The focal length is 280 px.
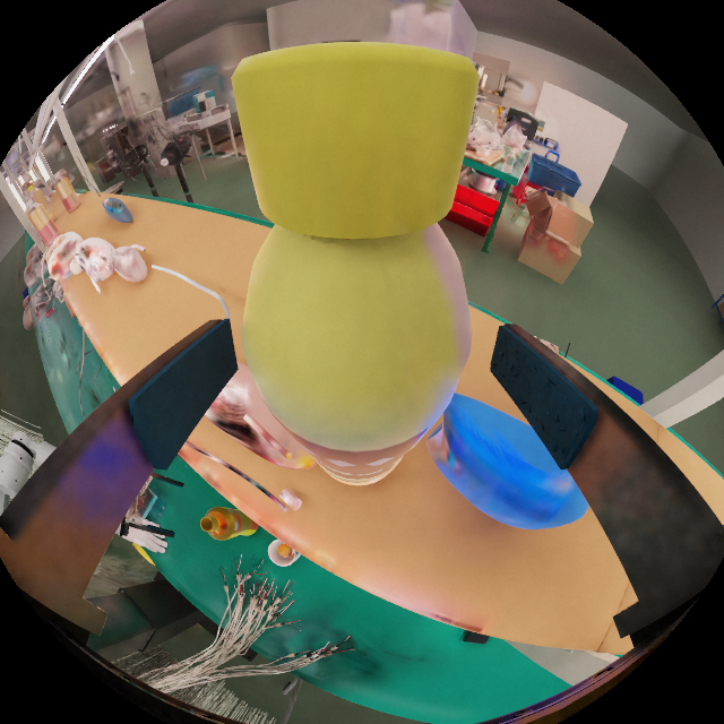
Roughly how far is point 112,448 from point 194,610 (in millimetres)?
907

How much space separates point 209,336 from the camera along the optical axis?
7.7cm

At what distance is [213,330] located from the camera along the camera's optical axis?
80mm

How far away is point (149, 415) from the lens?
49mm

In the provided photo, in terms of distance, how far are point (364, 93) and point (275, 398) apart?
5.9cm

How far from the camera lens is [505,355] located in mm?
88

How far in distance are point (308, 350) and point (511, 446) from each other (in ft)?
0.362

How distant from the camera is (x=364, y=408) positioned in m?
0.057

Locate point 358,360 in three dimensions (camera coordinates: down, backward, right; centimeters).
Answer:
(0.0, -4.9, -0.1)

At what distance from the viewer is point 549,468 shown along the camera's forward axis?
0.109 m

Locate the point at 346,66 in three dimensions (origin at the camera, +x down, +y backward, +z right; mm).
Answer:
(-27, -16, -1)

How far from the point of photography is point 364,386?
5.3 cm

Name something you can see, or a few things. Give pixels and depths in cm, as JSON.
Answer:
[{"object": "yellow drink bottle", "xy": [220, 529], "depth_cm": 41.6}, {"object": "big bottle", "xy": [391, 362], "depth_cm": 5.1}]

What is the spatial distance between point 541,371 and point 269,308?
0.068 m

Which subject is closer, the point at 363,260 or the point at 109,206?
the point at 363,260

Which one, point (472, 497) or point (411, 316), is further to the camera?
point (472, 497)

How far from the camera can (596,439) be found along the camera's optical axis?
0.146ft

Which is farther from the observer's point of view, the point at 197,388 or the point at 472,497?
the point at 472,497
